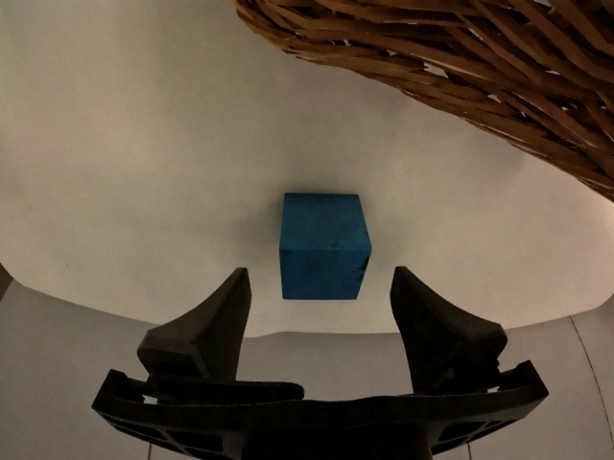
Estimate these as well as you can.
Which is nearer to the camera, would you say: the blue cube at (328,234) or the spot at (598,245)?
the blue cube at (328,234)
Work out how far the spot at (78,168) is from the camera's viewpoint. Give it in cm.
15.1 centimetres
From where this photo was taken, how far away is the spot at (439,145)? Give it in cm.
14.8 centimetres
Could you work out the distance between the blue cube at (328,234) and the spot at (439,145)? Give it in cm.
9.0 centimetres
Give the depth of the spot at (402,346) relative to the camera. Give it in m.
0.344 metres
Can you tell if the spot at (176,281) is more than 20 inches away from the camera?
no
